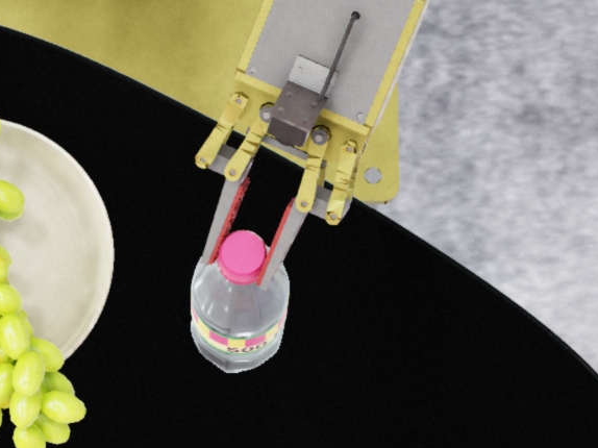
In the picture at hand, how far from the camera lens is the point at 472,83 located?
3044 millimetres

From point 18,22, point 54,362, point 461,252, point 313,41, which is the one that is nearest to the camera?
point 313,41

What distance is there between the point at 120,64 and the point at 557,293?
0.462 m

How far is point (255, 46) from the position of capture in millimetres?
2288

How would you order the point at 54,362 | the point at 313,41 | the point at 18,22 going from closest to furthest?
1. the point at 313,41
2. the point at 54,362
3. the point at 18,22

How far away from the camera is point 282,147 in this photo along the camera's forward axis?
91.01 inches

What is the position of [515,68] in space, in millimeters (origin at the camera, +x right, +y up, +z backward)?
(175, 126, -3049)

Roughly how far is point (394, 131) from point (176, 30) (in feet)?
0.577

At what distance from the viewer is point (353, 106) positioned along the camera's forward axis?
2.287 meters

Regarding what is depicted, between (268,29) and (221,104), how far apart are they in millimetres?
456

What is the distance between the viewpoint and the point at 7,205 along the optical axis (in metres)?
2.543

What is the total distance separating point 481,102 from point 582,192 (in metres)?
0.109

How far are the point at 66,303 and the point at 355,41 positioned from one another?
41.3 centimetres

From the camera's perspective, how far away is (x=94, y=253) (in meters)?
2.602

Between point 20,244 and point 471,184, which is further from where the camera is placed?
point 471,184

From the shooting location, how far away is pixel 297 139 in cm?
227.1

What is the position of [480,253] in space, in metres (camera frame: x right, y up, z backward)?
(0.145, -0.024, -3.011)

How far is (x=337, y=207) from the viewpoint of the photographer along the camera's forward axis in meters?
2.311

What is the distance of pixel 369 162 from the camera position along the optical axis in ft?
8.961

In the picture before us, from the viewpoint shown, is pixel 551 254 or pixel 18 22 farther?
pixel 551 254

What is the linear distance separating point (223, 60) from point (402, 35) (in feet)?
1.611

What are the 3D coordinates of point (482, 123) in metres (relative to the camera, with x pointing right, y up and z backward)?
(0.148, 0.081, -3.037)
